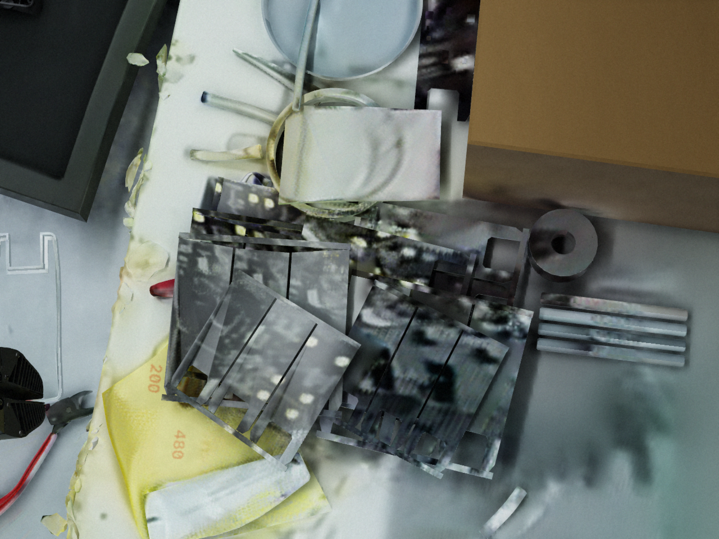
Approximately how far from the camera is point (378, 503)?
4.085ft

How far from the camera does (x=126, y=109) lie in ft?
4.573

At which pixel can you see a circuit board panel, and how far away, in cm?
[449, 412], 122.2 cm

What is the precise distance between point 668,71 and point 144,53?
1.238ft

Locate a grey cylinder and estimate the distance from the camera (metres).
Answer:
(574, 247), 1.248 metres

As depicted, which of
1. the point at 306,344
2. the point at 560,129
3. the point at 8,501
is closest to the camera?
the point at 560,129

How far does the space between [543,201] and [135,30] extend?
0.980ft

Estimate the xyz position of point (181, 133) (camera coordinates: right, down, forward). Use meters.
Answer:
(-0.118, -0.090, 1.295)

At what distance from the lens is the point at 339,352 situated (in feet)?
4.015

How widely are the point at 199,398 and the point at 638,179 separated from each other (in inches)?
12.14

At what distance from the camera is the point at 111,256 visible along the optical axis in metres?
1.373

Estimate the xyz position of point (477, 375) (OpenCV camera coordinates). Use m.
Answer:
(0.074, 0.067, 1.227)

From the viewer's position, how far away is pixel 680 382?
1.255 meters

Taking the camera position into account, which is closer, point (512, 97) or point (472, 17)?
point (512, 97)

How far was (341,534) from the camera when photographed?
4.074ft

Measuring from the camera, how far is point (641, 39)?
115.2 centimetres

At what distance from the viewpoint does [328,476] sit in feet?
4.098

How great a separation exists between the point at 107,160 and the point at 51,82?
85mm
